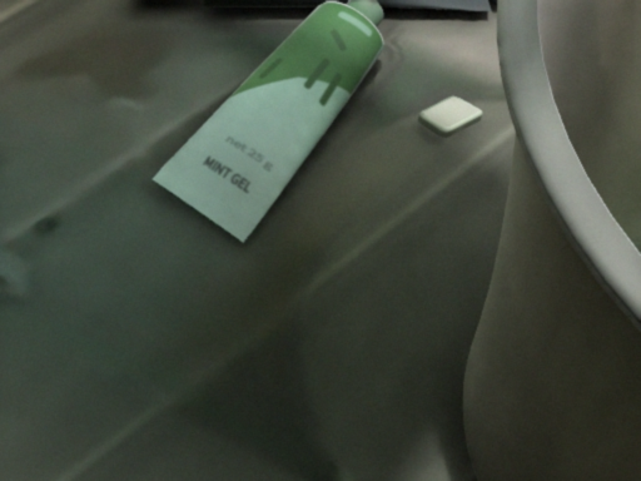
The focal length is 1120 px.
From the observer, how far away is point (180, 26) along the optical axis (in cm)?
34.0

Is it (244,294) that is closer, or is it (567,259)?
(567,259)

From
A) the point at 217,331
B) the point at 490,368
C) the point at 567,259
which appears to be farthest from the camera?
the point at 217,331

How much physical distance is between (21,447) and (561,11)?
0.17 meters

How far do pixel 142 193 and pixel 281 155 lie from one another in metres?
0.04

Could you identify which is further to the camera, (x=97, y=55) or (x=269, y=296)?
(x=97, y=55)

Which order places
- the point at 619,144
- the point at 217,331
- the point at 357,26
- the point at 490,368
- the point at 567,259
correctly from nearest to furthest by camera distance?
the point at 567,259, the point at 490,368, the point at 619,144, the point at 217,331, the point at 357,26

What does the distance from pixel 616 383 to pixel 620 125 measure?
0.10m

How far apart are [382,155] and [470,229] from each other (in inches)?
1.32

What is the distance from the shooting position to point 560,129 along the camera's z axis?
0.15 m

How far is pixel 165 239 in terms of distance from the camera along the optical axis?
0.995ft

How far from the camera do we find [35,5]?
0.34m

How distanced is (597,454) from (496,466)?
0.06m

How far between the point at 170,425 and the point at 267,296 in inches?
1.70

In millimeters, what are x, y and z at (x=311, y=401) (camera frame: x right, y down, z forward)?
(-2, 41, 282)

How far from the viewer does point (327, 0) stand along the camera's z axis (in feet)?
1.10

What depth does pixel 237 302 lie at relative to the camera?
29.5 centimetres

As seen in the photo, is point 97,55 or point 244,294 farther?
point 97,55

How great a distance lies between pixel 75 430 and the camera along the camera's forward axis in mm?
275

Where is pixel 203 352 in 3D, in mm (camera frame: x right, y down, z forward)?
(-30, 29, 287)

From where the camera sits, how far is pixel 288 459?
27.5 cm

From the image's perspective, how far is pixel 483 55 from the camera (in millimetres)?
342

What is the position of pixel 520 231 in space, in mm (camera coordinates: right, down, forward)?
(33, -2, 187)
